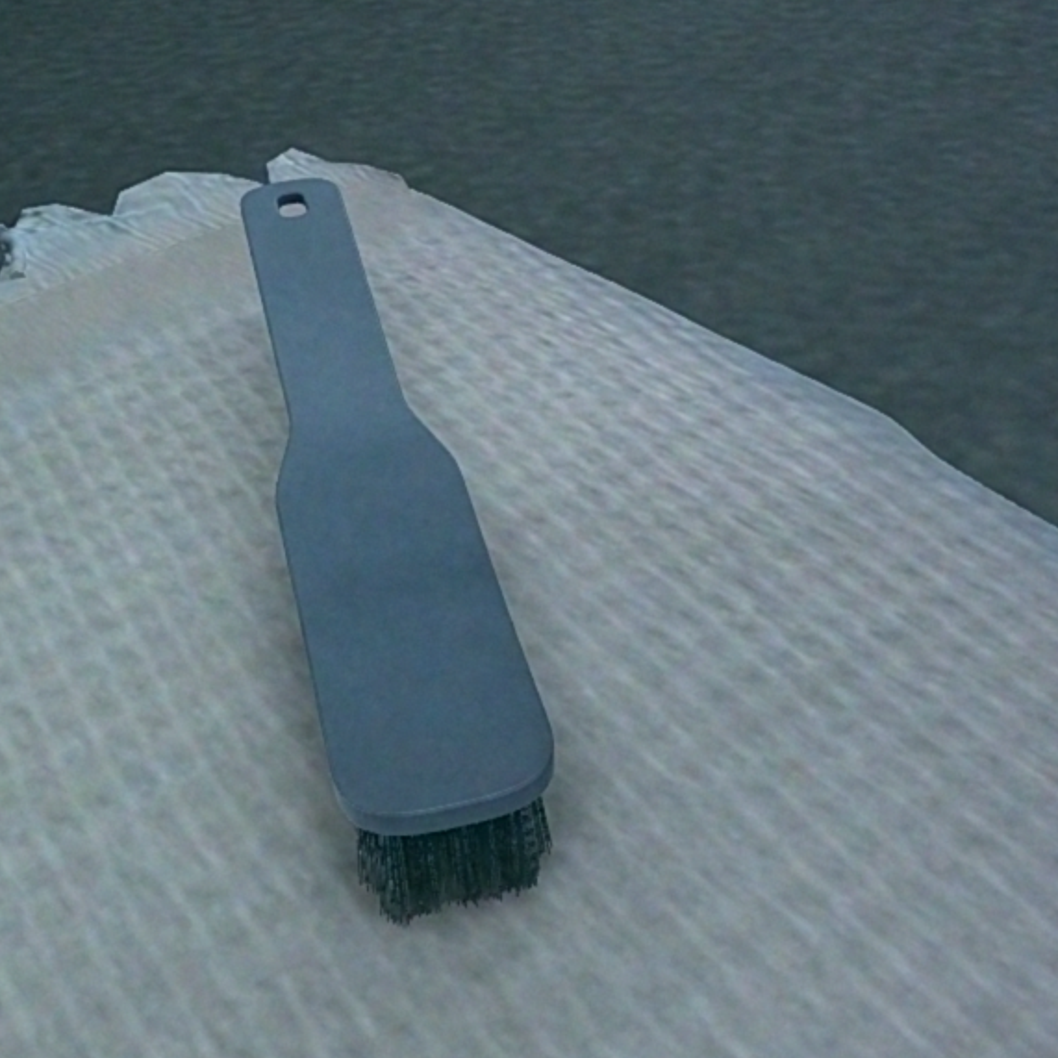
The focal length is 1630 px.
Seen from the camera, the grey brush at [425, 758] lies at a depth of 11in.
